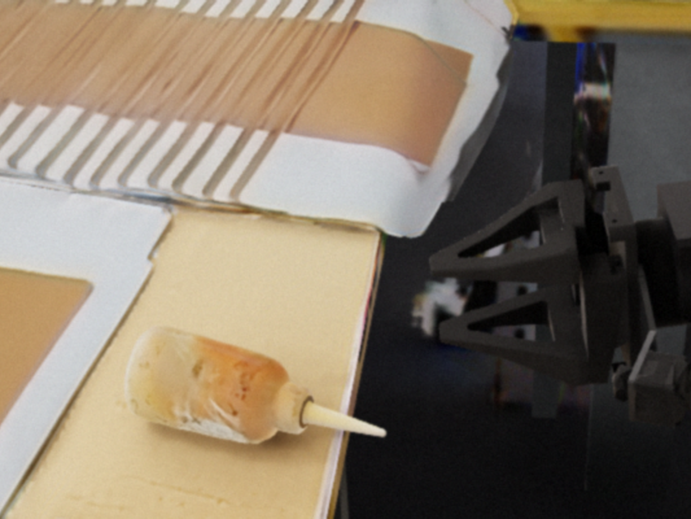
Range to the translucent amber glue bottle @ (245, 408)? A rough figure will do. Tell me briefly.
Approximately 89 cm.
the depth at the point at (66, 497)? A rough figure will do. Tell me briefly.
Its depth is about 90 cm.
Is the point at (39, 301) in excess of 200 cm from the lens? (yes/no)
No
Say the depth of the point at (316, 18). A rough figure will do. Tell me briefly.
Roughly 142 cm from the viewpoint.
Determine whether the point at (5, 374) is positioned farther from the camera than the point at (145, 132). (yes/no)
No
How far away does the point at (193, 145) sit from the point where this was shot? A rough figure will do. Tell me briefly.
Close to 122 cm.
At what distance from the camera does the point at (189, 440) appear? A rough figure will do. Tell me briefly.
Looks like 93 cm.
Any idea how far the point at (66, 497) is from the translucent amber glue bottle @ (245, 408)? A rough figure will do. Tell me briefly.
Roughly 12 cm in a straight line.
